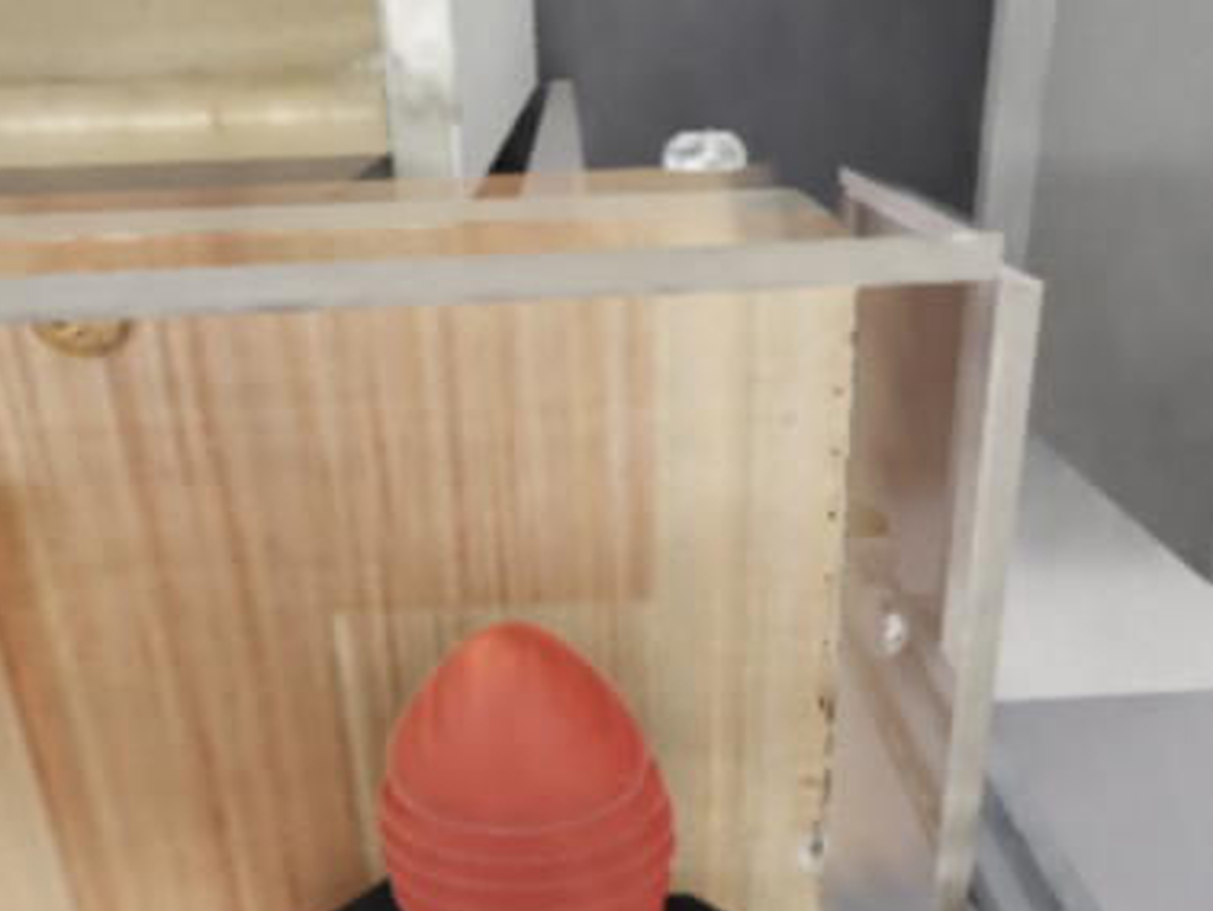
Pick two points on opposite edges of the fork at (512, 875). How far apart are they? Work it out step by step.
Real span ≈ 2.2 cm
Endpoints: (389, 875), (671, 875)
Span in the image = 671 - 389 = 282 px
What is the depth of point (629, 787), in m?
0.060
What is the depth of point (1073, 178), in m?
0.379
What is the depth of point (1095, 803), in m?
0.762
